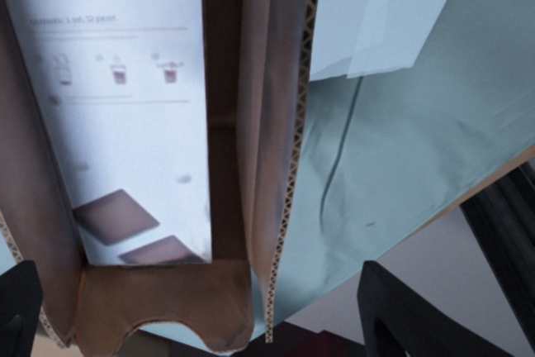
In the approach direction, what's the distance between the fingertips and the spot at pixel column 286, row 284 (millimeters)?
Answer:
It's 305 millimeters.
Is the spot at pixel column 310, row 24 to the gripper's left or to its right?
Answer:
That's right.
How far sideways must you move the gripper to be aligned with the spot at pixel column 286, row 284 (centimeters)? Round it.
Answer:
8 centimeters right, more or less.
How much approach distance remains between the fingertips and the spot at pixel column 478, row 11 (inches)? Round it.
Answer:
Approximately 10 inches.
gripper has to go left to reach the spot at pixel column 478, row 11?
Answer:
no
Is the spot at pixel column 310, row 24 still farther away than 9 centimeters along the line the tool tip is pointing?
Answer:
no
